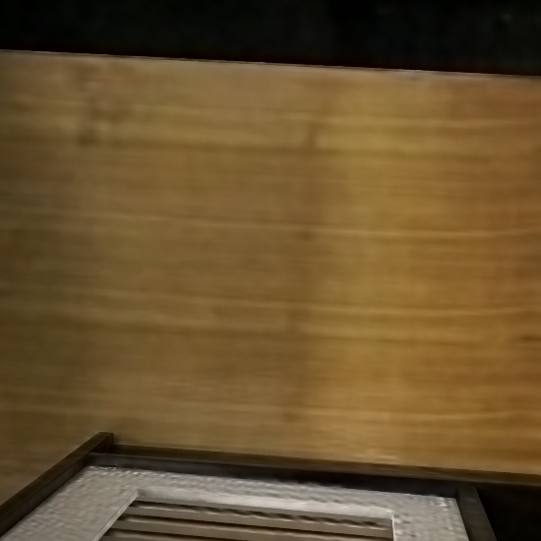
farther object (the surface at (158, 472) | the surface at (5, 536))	The surface at (158, 472)
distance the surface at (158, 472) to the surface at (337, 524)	6 inches
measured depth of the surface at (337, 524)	25 inches
